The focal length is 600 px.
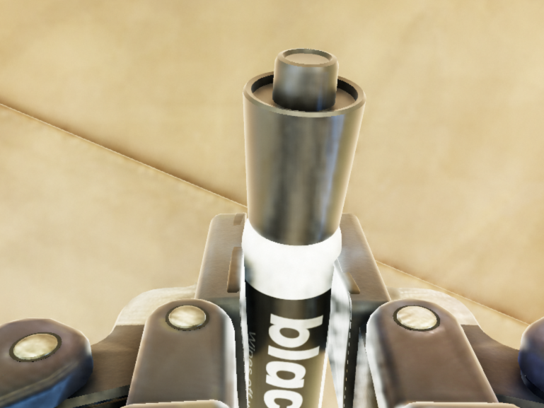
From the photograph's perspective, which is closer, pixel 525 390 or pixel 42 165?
pixel 525 390

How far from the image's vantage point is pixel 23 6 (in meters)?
0.155

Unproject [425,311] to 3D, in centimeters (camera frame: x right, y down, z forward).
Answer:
(2.0, 1.4, 7.7)

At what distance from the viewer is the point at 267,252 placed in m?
0.095

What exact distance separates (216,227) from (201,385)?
0.048 m

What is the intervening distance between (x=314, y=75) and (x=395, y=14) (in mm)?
88

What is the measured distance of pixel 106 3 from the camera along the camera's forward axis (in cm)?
15.5

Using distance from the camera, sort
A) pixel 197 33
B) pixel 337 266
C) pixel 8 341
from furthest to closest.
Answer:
pixel 197 33 > pixel 337 266 > pixel 8 341

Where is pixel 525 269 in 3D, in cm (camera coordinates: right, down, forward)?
(7.9, 2.0, 18.8)

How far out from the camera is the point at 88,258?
176 mm

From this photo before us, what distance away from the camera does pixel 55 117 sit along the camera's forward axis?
0.542 feet

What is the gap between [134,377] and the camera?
6.7 centimetres

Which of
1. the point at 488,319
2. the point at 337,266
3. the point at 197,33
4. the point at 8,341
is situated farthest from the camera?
the point at 488,319

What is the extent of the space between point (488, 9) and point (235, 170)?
0.081 metres

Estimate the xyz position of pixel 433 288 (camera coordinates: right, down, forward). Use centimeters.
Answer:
(5.0, 2.6, 18.5)

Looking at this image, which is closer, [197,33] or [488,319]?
[197,33]

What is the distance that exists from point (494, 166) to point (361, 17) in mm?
59

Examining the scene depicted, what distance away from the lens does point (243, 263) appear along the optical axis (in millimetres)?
100

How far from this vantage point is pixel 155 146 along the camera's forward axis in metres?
0.169

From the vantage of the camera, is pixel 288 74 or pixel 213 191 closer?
pixel 288 74

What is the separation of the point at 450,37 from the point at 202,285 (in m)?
0.109

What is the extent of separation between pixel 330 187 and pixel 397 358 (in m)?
0.029

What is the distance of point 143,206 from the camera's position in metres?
0.171
